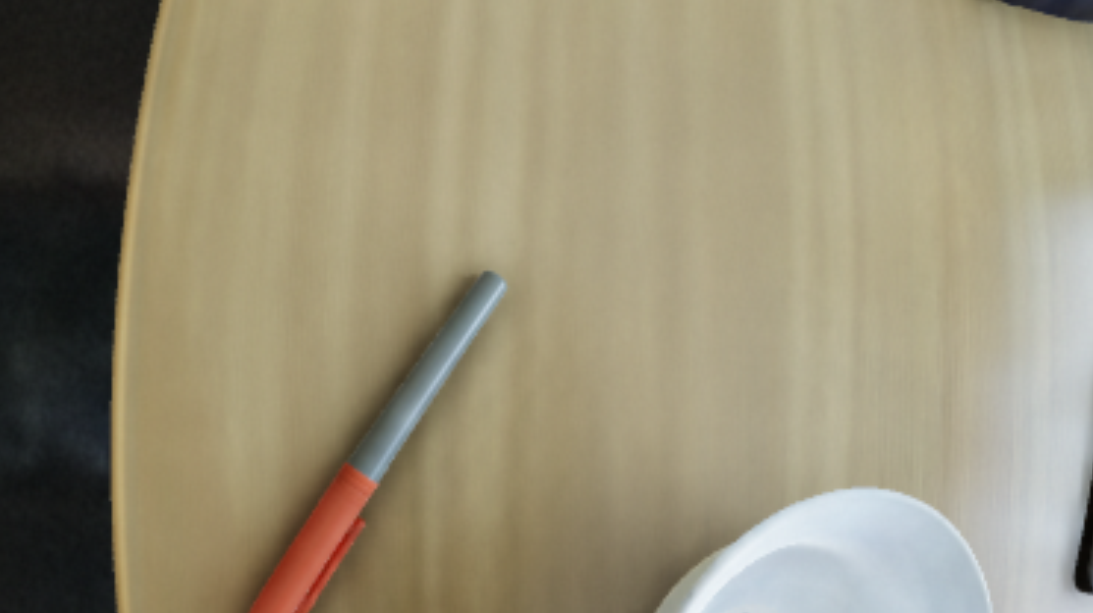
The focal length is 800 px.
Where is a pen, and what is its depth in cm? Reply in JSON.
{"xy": [440, 355], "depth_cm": 23.9}
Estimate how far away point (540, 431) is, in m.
0.261
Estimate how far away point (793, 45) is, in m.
0.317
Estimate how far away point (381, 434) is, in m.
0.230
